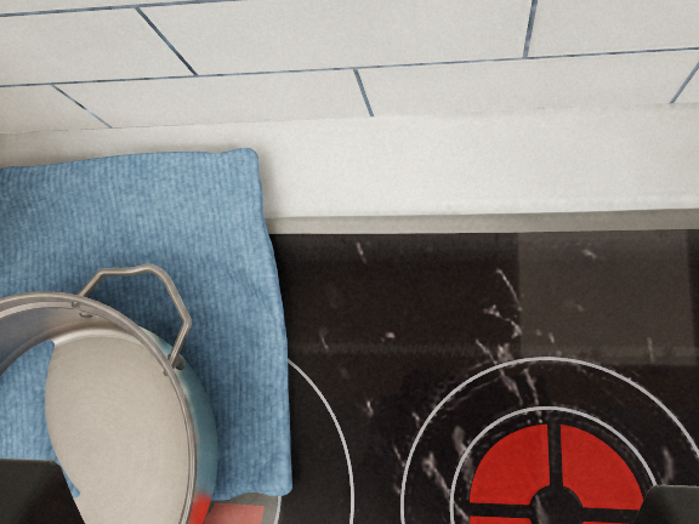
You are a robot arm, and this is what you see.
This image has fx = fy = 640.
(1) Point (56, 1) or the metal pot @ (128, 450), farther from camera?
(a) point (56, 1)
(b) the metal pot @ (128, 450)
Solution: (b) the metal pot @ (128, 450)
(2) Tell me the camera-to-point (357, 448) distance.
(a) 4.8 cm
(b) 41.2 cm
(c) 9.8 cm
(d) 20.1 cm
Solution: (d) 20.1 cm
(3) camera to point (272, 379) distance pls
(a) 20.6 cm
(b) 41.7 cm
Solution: (a) 20.6 cm
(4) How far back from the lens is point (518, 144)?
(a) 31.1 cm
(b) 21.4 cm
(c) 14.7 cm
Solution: (b) 21.4 cm
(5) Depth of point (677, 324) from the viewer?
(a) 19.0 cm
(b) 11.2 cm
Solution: (a) 19.0 cm
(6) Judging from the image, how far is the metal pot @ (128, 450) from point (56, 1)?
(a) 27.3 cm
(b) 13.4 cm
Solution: (b) 13.4 cm
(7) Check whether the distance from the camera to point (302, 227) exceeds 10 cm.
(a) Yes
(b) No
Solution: (a) Yes
